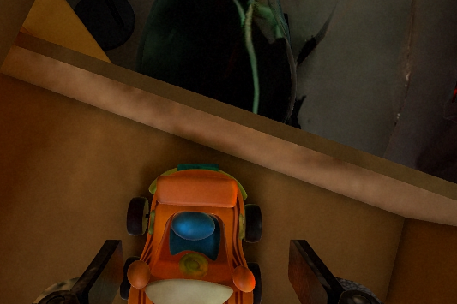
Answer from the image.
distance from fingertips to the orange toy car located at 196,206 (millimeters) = 28
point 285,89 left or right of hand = right
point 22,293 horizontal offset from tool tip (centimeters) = left by 14.1
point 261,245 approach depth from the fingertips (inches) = 2.6
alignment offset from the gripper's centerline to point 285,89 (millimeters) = right by 130, up by 94
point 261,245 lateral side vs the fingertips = right
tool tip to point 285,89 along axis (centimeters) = 28.9
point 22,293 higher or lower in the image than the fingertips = lower
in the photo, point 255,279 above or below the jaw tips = below
